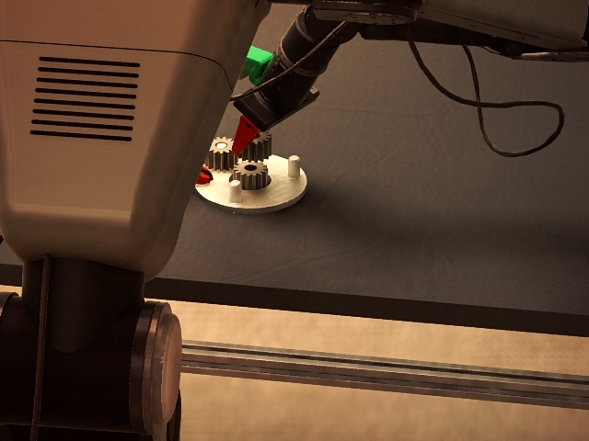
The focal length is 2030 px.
Find the distance between the silver carrier plate at (288, 189) and the camera. I need it in metres. Leave out the unit.
Answer:
2.44
Find the distance between the spot at pixel (569, 127) and the camera. I need it in metres. Leave out the unit.
Answer:
2.60
Find the distance between the spot at pixel (388, 345) and the camera. I need it in metres. Leave out the unit.
Answer:
3.76
Find the distance between the spot at pixel (577, 193) and the camera. I need it in metres. Leave out the unit.
Answer:
2.46
